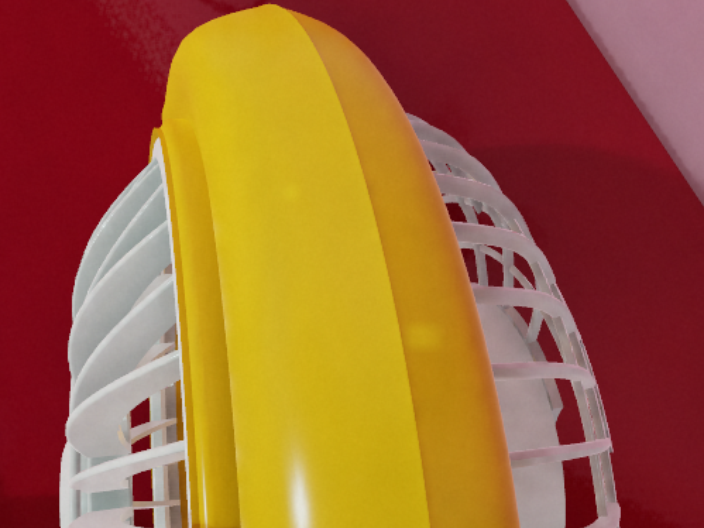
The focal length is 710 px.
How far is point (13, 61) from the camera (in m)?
0.338
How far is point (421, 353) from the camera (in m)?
0.087
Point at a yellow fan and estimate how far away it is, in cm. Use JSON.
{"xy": [429, 465], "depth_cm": 8.2}
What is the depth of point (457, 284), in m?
0.096
